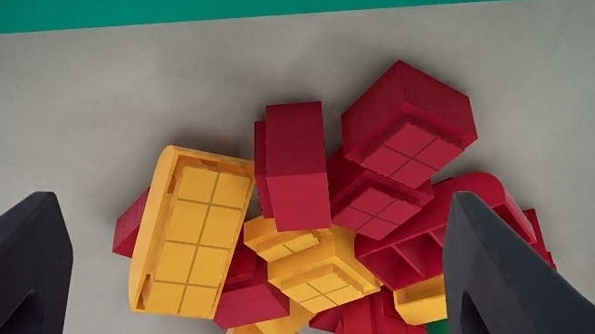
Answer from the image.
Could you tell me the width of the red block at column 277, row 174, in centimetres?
2.4 centimetres
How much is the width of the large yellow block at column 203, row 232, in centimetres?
3.6 centimetres
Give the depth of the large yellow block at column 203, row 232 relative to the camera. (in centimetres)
26.2 centimetres
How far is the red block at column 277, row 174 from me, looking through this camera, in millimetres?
235 millimetres
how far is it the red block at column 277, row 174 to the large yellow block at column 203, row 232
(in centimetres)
4.3 centimetres
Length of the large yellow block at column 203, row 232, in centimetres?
6.2 centimetres
